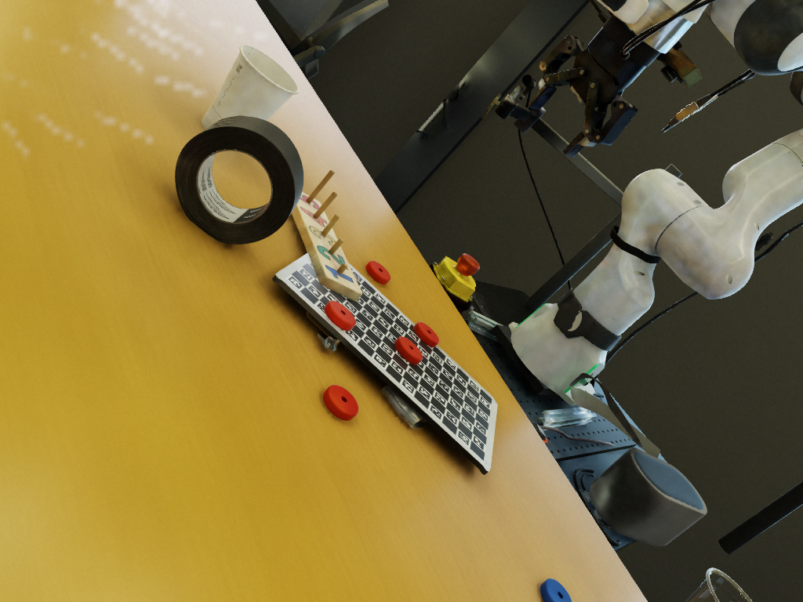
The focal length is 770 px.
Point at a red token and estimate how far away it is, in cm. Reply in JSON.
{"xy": [332, 397], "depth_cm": 71.5}
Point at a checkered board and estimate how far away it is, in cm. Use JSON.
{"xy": [422, 383], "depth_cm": 84.6}
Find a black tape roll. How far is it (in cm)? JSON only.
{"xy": [190, 183], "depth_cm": 77.1}
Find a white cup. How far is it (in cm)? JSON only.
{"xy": [267, 86], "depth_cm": 93.8}
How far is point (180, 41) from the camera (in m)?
1.15
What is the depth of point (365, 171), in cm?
132.4
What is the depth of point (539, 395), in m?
1.37
